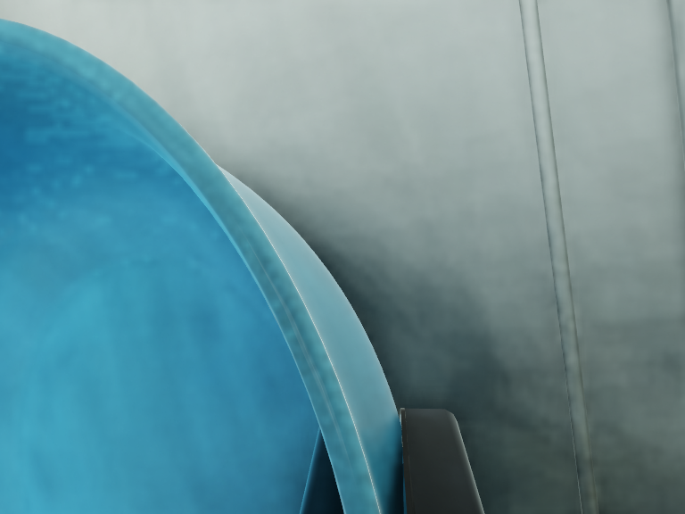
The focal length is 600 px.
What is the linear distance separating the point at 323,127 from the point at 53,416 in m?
0.070

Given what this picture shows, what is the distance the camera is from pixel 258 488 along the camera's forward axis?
8.8cm

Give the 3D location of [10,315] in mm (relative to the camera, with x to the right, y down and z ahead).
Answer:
(-60, 11, 111)

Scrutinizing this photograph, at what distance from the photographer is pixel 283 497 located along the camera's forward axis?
0.086 meters

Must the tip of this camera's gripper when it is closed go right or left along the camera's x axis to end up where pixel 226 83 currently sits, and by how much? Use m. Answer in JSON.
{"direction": "left", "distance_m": 0.026}

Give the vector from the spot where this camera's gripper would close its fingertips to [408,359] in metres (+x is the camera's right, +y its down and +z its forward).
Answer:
(0.005, -0.012, 0.020)

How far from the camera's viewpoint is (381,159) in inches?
3.70

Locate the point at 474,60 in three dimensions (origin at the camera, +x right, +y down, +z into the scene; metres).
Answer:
(0.019, -0.028, 0.085)

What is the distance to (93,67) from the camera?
0.052 meters

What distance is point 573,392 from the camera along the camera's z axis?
0.269ft

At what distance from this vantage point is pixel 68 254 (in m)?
0.105

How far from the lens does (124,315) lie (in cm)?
10.1

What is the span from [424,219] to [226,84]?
4.4 cm

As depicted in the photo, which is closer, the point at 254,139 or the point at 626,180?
the point at 626,180

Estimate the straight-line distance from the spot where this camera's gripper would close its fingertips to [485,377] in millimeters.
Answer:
24

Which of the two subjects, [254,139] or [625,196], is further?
[254,139]

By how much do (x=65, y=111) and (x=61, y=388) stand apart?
0.057m

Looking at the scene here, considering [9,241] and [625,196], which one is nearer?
[625,196]

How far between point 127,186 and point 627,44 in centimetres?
7.3

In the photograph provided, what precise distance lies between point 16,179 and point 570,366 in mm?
87

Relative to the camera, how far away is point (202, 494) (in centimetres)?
9.2

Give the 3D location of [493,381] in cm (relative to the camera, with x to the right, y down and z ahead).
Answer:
(2.3, 1.9, 8.9)

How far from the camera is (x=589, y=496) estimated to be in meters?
0.083

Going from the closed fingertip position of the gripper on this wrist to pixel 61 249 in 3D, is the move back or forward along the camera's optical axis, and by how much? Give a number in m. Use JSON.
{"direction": "forward", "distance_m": 0.029}

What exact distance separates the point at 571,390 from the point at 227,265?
52mm
